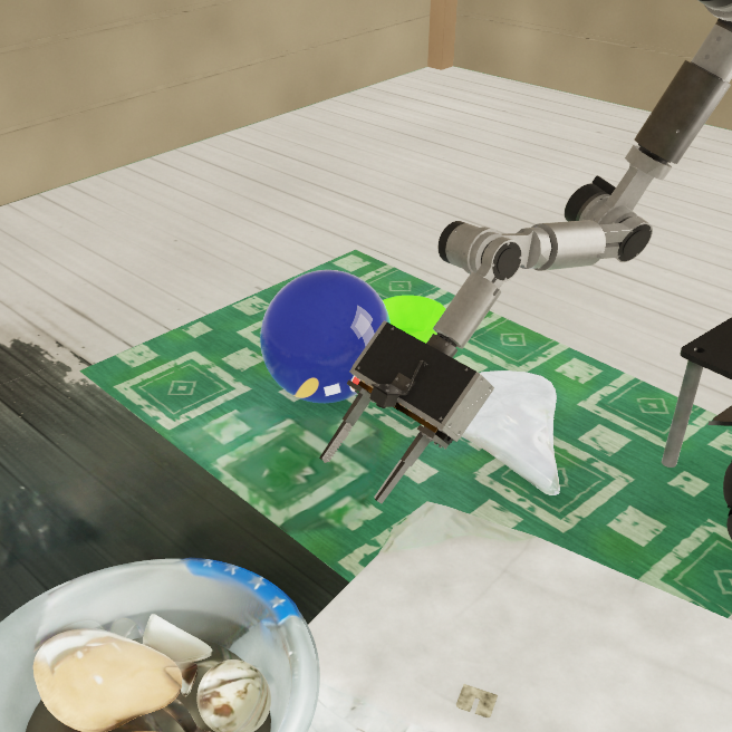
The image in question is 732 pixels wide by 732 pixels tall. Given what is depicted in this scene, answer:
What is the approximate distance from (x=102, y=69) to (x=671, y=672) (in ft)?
6.944

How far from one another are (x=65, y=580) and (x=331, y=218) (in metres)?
1.319

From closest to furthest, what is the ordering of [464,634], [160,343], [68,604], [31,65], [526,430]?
[68,604]
[464,634]
[526,430]
[160,343]
[31,65]

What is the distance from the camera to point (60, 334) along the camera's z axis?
185.3 cm

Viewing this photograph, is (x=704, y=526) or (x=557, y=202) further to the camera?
(x=557, y=202)

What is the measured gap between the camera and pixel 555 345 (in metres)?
1.819

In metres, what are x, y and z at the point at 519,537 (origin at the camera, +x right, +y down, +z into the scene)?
(0.229, 0.257, 1.351)

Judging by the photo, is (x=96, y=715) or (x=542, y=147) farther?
(x=542, y=147)

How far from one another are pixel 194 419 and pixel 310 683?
0.737m

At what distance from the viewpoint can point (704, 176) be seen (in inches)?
100.69

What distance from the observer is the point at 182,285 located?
2.035m

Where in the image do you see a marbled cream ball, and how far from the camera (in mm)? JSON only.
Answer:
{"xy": [225, 692], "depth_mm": 982}

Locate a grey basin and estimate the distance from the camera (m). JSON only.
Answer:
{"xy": [260, 631], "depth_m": 1.060}

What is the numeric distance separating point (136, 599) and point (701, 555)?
2.653 ft

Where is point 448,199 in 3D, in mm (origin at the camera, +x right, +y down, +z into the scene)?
(213, -436, 2438)

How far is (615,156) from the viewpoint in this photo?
2690mm

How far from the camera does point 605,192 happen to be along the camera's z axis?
1.314 m

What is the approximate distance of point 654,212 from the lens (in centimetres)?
236.0

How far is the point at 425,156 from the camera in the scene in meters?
2.701
